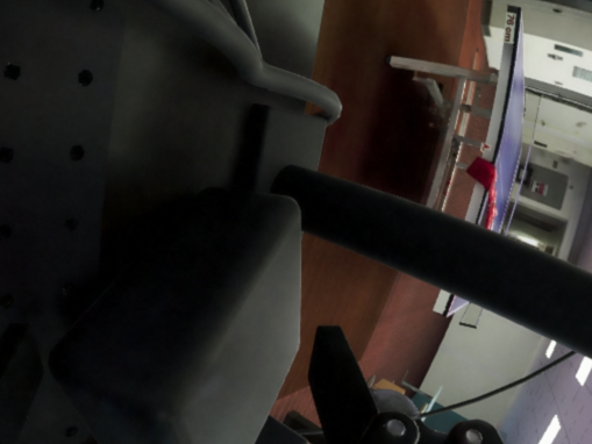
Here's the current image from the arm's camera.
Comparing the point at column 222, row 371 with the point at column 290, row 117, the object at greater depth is the point at column 290, row 117.
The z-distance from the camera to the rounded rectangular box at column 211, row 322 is 116 mm.
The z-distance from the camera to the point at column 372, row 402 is 90 mm.
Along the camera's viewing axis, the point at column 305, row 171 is 214 mm out.
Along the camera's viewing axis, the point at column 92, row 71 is 116 mm out.
